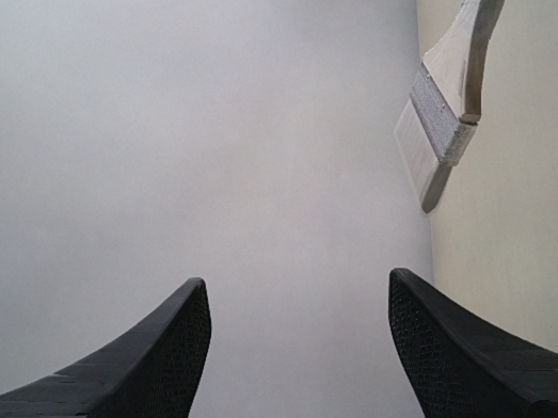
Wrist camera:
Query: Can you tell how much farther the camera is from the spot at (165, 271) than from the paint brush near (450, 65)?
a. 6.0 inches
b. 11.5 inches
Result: b.
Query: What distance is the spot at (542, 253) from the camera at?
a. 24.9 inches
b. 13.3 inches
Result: b.
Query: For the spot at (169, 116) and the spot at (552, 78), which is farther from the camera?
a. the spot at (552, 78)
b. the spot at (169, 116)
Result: b.
